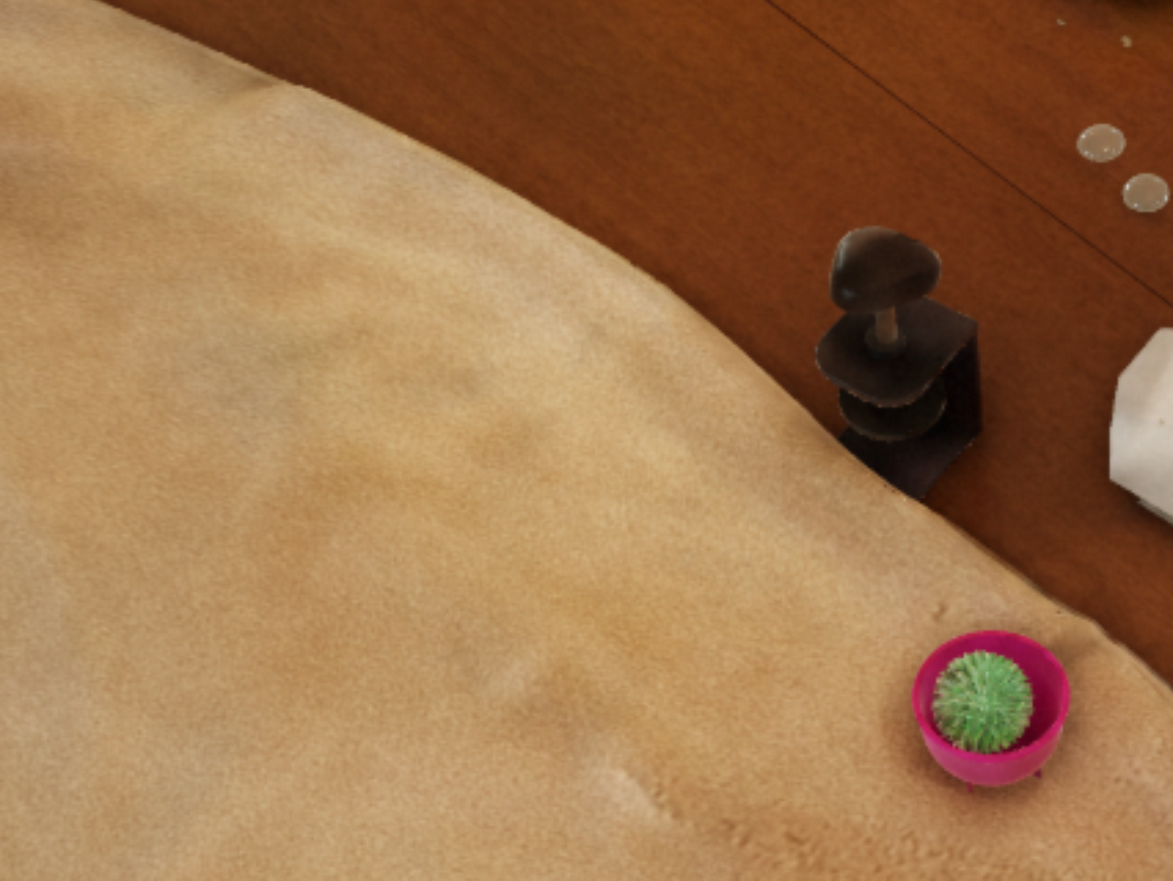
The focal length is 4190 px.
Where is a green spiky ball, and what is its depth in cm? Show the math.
Location: (976, 706)
Endpoints: (933, 702), (1031, 702)
Span in the image = 1031 - 933 = 98 px
True span ≈ 3.8 cm
Depth = focal length × true span / span in the image = 4190 × 3.8 / 98 = 162.5 cm
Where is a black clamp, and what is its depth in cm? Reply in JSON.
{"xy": [893, 384], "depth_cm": 165.4}
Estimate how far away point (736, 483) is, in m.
1.68
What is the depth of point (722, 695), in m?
1.64
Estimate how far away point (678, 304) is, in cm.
175.2
